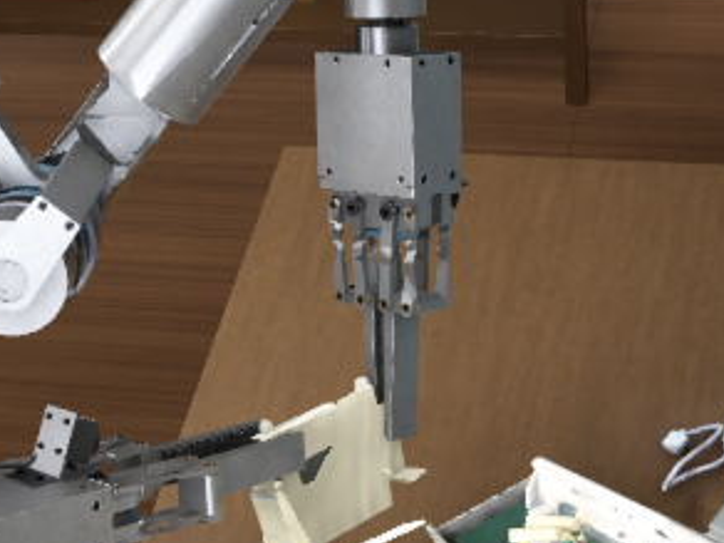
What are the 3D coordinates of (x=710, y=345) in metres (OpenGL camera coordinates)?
(0.257, -0.055, -1.566)

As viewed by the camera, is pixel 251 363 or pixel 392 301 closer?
pixel 392 301

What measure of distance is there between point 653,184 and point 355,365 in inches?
11.88

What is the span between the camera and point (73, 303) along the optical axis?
9.239ft

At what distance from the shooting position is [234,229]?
113.98 inches

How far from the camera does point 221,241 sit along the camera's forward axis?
2.88 metres

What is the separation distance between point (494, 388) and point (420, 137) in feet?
1.32

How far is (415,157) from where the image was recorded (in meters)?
1.19

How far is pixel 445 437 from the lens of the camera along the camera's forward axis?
152.5 centimetres

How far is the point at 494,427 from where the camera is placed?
1.53 meters

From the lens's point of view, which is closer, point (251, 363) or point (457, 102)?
point (457, 102)

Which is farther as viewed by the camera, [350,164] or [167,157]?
[167,157]

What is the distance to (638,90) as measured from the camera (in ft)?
9.93

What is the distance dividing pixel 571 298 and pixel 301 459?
48.0cm

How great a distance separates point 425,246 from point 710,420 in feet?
1.20

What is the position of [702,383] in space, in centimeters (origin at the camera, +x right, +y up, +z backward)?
(24.8, -8.1, -153.9)

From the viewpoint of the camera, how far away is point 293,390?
1.58m
